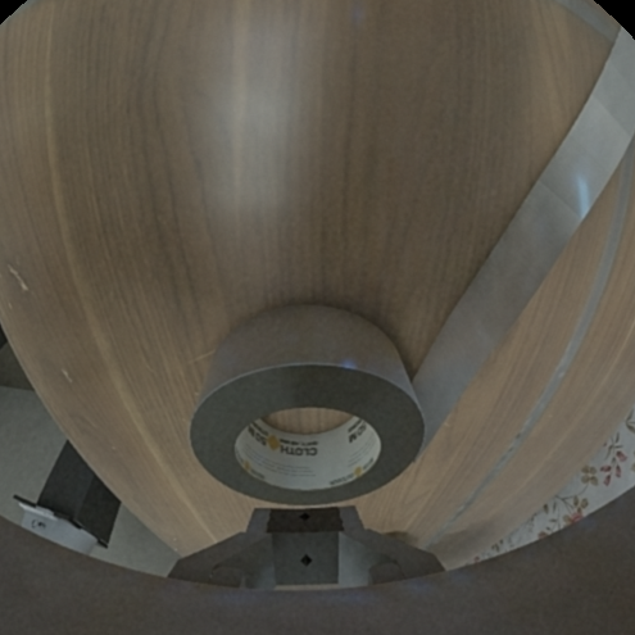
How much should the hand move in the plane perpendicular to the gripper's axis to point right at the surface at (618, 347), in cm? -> Pointing the fingers straight at the surface at (618, 347) calls for a shift of 30.7 centimetres to the right and 5.8 centimetres up.
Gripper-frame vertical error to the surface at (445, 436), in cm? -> The TCP, moving up or down in gripper coordinates to center on the surface at (445, 436), needs to go 1.2 centimetres down.
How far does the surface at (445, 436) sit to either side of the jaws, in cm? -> With respect to the gripper tips, the lateral displacement of the surface at (445, 436) is 12.1 centimetres to the right.
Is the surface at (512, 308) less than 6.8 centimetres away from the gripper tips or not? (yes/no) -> No
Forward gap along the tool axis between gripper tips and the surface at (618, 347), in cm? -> Along where the gripper points, the separation between its tips and the surface at (618, 347) is 9.5 centimetres.
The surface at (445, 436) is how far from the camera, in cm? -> The distance from the camera to the surface at (445, 436) is 23.2 centimetres.
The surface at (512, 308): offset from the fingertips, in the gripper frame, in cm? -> Measured from the fingertips in gripper coordinates, the surface at (512, 308) lies 9.8 centimetres to the right, 7.5 centimetres up and 3.2 centimetres forward.
